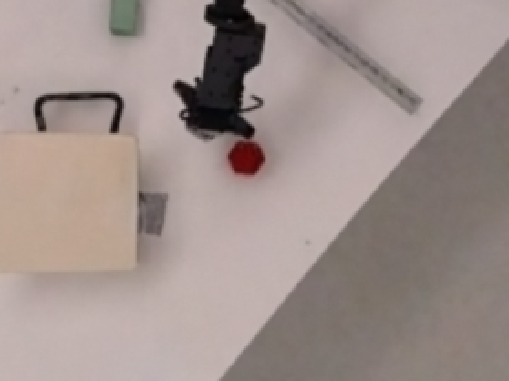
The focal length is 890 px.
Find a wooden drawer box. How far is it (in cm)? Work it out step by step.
Position in the image: (90, 188)
Opposite edges: (62, 271), (65, 133)
Apparent span = sqrt((65 - 62)^2 + (271 - 133)^2) = 138 px
True span: about 14.6 cm
Depth = focal length * true span / apparent span = 890 * 14.6 / 138 = 94.2 cm
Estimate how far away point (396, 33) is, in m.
1.15
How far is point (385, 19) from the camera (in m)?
1.15
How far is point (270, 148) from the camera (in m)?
1.09
